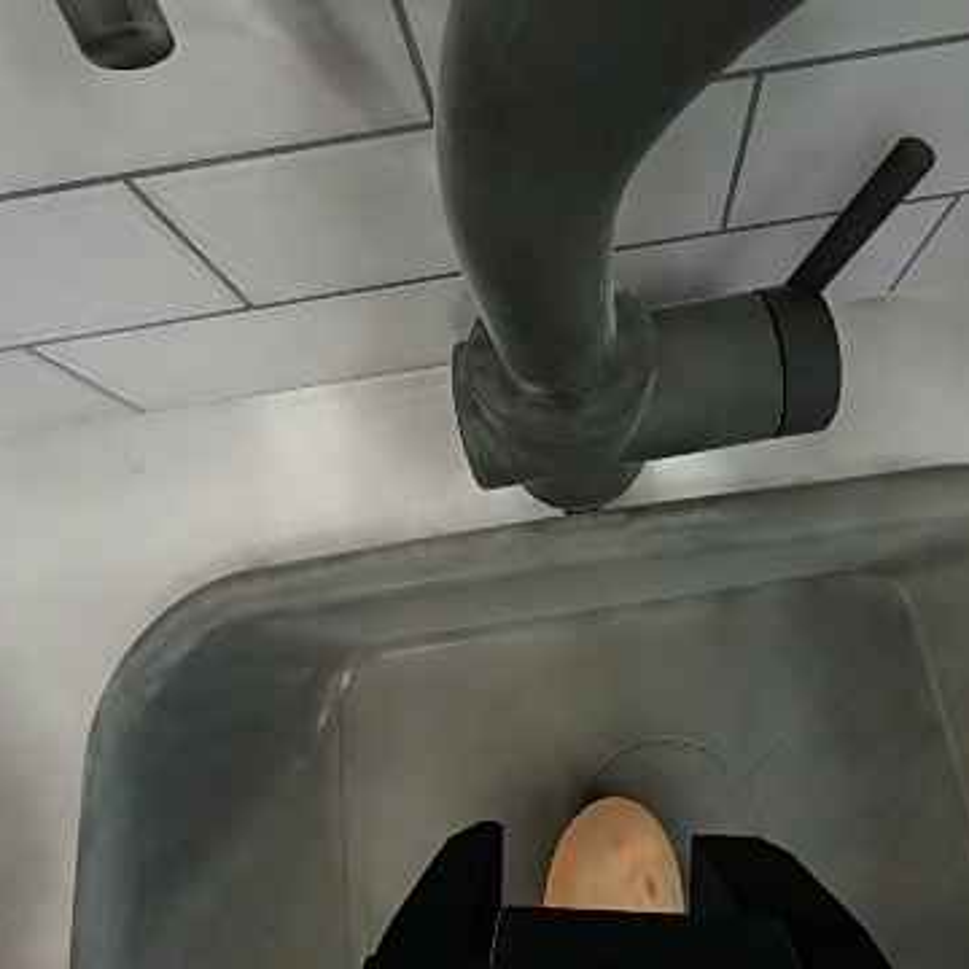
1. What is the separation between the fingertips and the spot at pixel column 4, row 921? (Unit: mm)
~129 millimeters
